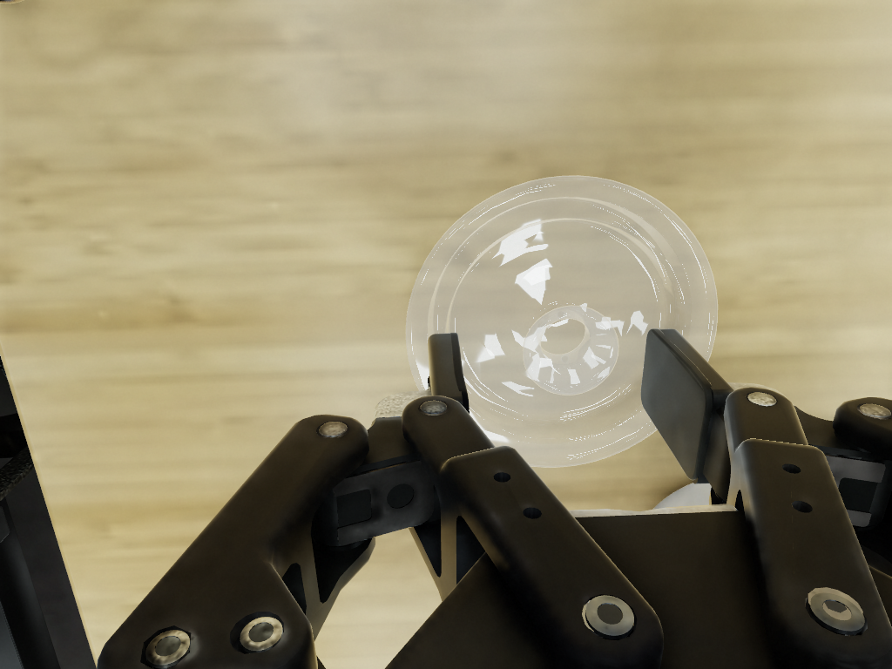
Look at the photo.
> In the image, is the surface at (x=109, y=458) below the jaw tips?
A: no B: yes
B: yes
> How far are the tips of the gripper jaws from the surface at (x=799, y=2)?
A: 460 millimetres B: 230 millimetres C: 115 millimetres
C: 115 millimetres
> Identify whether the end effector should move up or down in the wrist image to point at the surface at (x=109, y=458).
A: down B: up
A: down
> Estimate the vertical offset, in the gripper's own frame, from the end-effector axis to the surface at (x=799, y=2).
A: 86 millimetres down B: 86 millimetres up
B: 86 millimetres up
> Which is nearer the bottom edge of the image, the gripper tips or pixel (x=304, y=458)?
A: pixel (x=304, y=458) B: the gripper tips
A: pixel (x=304, y=458)
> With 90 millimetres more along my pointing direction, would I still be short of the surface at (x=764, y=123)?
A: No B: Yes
A: No
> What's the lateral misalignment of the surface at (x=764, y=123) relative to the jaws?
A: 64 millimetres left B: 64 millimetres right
B: 64 millimetres right
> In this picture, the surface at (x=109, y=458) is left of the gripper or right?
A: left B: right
A: left
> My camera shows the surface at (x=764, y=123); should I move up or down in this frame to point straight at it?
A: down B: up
B: up
